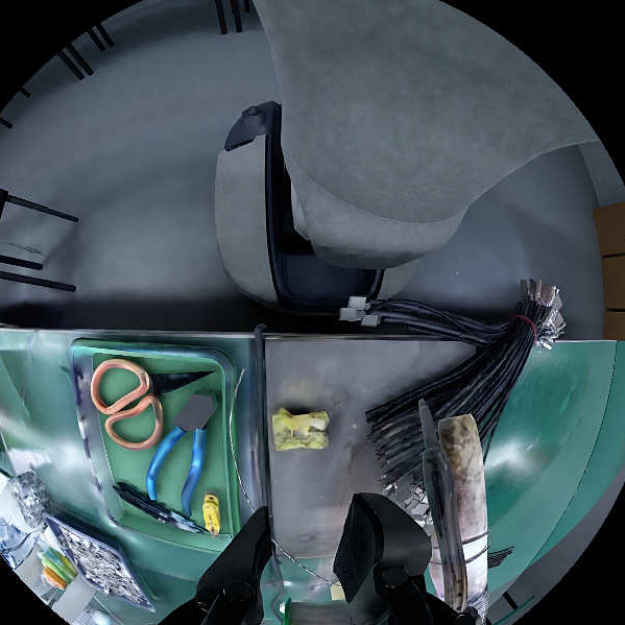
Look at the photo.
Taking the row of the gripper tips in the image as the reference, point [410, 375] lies above it.
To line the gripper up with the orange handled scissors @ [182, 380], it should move 0.093 m to the left and 0.027 m up.
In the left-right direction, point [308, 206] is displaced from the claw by 0.011 m to the right.
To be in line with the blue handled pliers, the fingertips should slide 0.074 m to the left.
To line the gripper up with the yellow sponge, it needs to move 0.010 m to the left.
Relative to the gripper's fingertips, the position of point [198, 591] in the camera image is lower.
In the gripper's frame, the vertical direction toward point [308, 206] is up.
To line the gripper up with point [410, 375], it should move 0.095 m to the right and 0.028 m up.
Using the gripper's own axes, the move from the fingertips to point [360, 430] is 0.052 m to the right, 0.019 m down and 0.098 m forward.
